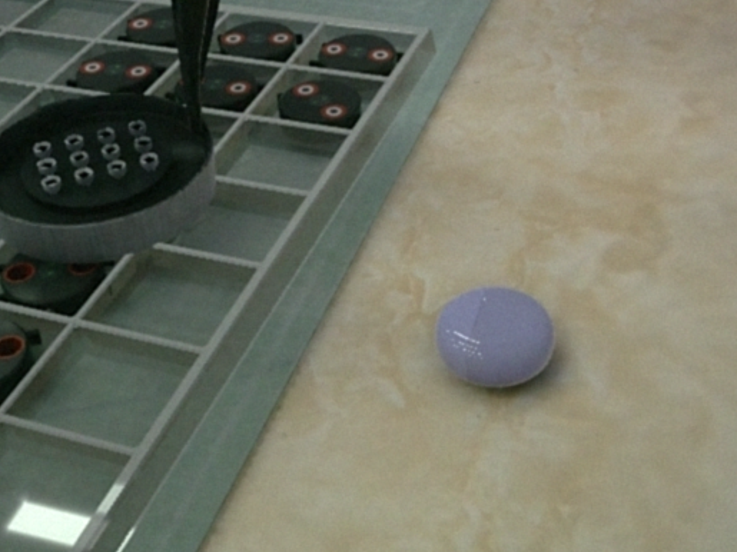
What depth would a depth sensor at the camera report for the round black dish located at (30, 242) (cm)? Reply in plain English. The depth of the round black dish located at (30, 242) is 50.7 cm.
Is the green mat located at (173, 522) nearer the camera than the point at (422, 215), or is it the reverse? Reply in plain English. Weighing the green mat located at (173, 522) against the point at (422, 215) for camera distance, the nearer is the green mat located at (173, 522).
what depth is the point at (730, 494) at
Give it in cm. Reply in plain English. The distance between the lens and the point at (730, 494) is 42.0 cm.
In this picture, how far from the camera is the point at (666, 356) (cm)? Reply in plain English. The point at (666, 356) lies at roughly 47.5 cm from the camera.
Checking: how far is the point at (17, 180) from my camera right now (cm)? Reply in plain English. The estimated depth of the point at (17, 180) from the camera is 53.6 cm.
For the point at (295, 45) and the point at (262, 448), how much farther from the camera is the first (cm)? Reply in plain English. Relative to the camera, the point at (295, 45) is deeper than the point at (262, 448) by 21.5 cm.
